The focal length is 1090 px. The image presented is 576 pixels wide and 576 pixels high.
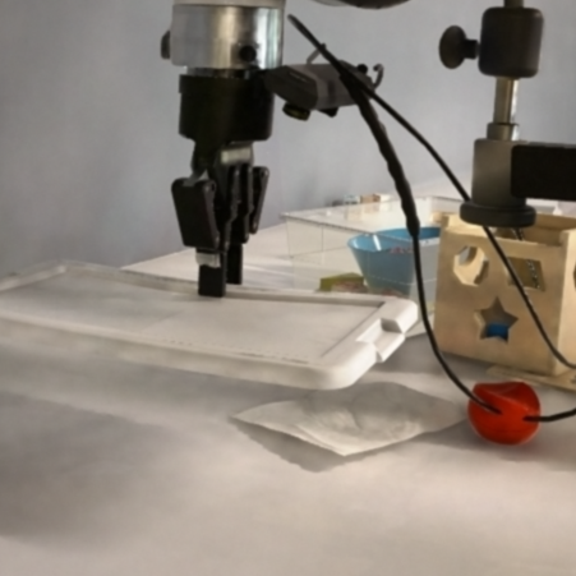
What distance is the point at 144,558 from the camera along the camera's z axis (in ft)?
2.151

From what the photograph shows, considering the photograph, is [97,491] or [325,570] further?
[97,491]

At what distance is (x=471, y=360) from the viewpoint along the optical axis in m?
1.123

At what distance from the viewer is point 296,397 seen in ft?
3.179

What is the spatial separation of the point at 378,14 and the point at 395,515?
153.7 cm

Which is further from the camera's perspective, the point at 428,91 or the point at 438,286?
the point at 428,91

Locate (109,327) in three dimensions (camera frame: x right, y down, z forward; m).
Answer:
(-0.122, 0.027, 0.742)

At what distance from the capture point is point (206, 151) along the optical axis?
2.737 feet

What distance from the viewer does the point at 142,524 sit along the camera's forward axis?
701 millimetres

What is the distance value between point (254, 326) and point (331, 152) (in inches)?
49.68

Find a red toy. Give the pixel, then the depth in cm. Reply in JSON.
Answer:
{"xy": [519, 431], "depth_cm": 87.8}

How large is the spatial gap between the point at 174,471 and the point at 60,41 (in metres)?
0.653

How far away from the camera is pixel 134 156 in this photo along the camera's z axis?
4.688 feet

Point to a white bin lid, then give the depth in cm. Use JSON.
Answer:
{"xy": [270, 341], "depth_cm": 74.3}

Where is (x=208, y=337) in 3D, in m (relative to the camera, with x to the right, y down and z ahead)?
(-0.054, 0.034, 0.747)

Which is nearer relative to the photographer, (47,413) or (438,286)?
(47,413)

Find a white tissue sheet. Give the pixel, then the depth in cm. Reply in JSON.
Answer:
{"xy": [387, 404], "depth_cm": 94.3}

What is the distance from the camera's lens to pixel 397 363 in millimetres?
1096

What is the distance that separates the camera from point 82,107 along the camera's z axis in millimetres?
1311

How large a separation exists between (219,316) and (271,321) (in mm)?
44
